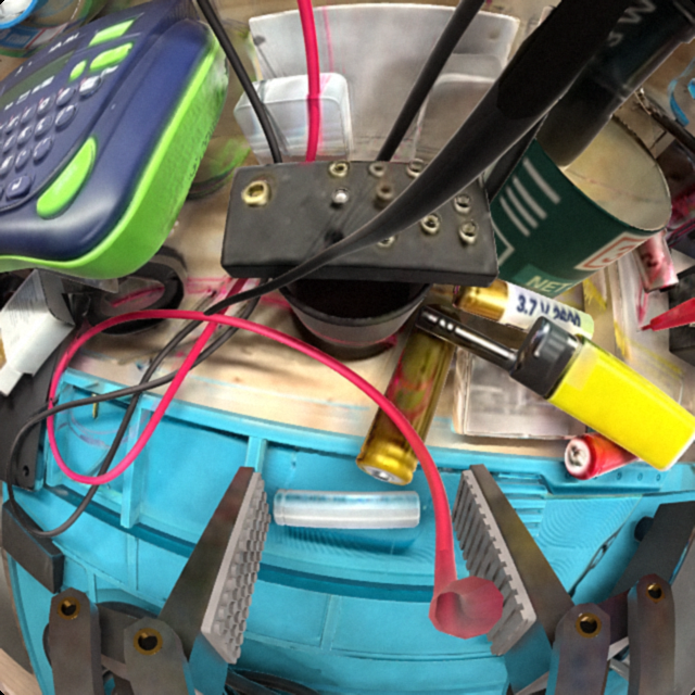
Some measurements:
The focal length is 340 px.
Operator: Out of the point at (x=539, y=219) and the point at (x=380, y=626), which is closer in?
a. the point at (x=539, y=219)
b. the point at (x=380, y=626)
Robot: a
Operator: Please determine how far apart the point at (x=380, y=626) and the yellow lighter at (x=620, y=411) are.
a. 7.9 inches
b. 4.8 inches
Robot: b
Operator: Can you see whether the point at (x=192, y=356) or the point at (x=465, y=192) is farther from the camera?
a. the point at (x=465, y=192)
b. the point at (x=192, y=356)
Robot: b
Operator: Find the depth of the point at (x=590, y=152).
a. 3.7 inches
b. 2.4 inches
c. 5.5 inches
Robot: a
Operator: Tell me the distance from the camera to the yellow lighter at (x=620, y=411).
a. 5.4 inches
b. 3.3 inches
c. 8.9 inches
Robot: b
